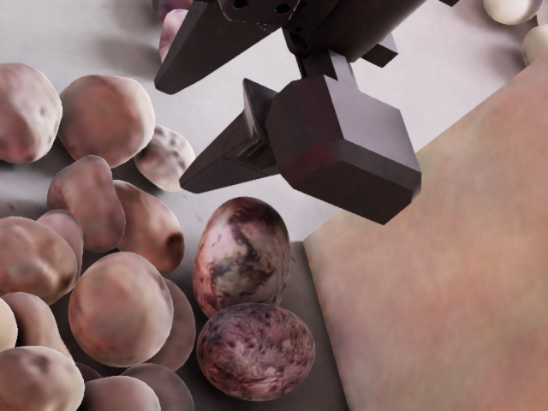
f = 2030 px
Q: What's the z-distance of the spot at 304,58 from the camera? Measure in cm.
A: 81.9 cm
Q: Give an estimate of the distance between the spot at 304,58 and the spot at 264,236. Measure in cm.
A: 7.4 cm
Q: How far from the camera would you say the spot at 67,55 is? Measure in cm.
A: 90.6 cm
